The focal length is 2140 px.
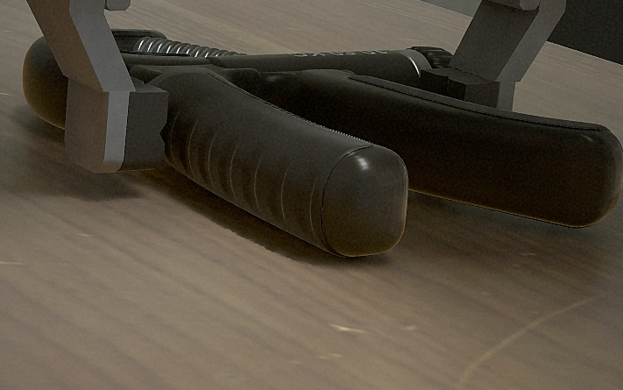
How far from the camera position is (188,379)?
339mm

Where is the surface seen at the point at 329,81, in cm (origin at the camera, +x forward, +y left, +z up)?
(48.9, -0.4, 2.6)

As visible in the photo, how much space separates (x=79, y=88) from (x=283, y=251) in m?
0.06

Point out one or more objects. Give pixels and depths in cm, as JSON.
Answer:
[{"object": "black grip strengthener", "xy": [353, 113], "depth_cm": 47.9}]

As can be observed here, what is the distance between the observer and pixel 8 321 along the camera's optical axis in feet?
1.18

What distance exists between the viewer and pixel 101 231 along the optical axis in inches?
16.60

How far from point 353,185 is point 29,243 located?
6.3 centimetres

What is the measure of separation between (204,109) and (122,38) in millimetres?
92

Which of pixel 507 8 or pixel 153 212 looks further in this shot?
pixel 507 8

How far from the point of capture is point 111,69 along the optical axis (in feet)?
1.43

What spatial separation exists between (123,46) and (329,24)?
0.18 metres

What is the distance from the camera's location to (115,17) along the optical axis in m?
0.68

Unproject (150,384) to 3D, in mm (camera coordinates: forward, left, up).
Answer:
(335, 25, -30)

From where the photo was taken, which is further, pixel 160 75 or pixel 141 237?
pixel 160 75

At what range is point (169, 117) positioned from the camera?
18.22 inches

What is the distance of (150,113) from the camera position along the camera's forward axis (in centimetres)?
44.4

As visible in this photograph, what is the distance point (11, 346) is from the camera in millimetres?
347

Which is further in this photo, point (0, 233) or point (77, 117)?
point (77, 117)
